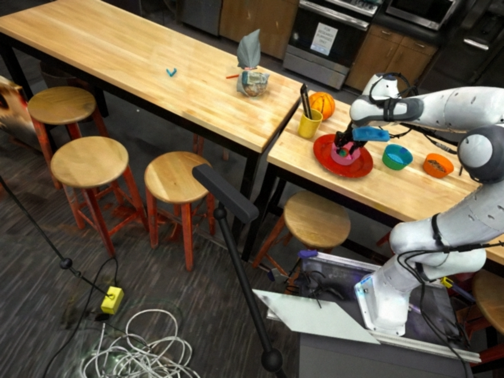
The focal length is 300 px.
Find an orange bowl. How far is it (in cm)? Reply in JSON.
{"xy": [445, 163], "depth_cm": 130.8}
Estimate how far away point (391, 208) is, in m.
1.125
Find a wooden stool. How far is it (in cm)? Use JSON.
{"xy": [327, 224], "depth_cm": 141.9}
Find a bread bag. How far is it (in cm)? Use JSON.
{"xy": [248, 45], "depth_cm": 138.6}
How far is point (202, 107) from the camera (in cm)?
132.3
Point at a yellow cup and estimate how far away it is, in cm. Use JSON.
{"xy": [309, 125], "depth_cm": 124.7}
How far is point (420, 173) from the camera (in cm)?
128.4
